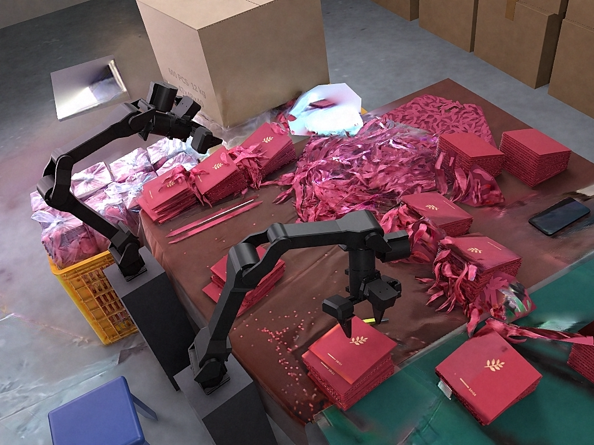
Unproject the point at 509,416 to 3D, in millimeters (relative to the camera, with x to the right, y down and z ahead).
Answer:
(427, 390, 1074)

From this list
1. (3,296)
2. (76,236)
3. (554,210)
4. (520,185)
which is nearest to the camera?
(554,210)

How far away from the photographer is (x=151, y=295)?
1535mm

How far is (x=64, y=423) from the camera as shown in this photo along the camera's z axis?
149.1 centimetres

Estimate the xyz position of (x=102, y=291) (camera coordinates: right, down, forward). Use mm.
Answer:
(-676, 239, 1861)

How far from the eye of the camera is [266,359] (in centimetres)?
126.5

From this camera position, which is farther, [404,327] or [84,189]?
[84,189]

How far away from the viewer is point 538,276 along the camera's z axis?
1.322 metres

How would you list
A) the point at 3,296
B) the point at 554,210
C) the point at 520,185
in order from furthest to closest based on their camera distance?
the point at 3,296
the point at 520,185
the point at 554,210

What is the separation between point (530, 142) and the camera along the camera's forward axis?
1537 mm

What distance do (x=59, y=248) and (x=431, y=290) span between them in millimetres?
1183

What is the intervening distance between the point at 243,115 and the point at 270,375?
1119 millimetres

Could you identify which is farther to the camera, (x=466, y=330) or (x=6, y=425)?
(x=6, y=425)

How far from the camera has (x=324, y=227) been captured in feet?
3.408

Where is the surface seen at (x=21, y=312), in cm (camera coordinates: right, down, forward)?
(-113.1, 37.1, 219.6)

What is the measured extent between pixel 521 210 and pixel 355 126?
0.641 m

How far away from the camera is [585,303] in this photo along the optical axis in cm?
123.5

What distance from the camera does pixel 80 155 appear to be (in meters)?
1.248

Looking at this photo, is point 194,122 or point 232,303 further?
point 194,122

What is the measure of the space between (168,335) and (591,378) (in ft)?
3.786

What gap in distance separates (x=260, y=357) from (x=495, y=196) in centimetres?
79.7

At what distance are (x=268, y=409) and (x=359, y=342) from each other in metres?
0.326

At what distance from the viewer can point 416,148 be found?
166.8 cm
